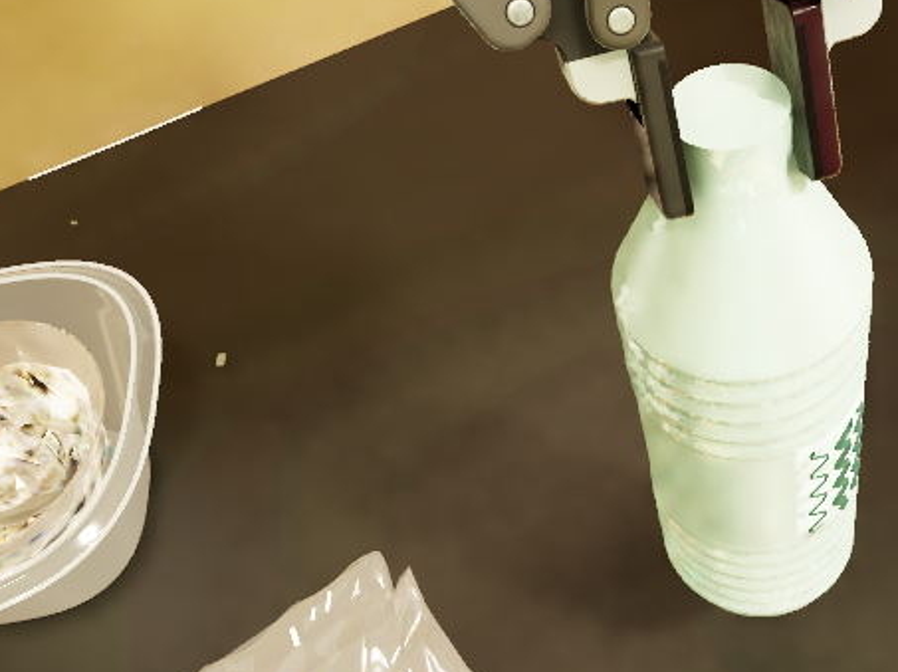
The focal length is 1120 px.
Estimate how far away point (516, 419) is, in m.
0.507
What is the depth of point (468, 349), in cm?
53.5
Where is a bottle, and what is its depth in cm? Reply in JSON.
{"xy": [724, 322], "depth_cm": 25.1}
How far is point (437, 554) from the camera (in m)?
0.471
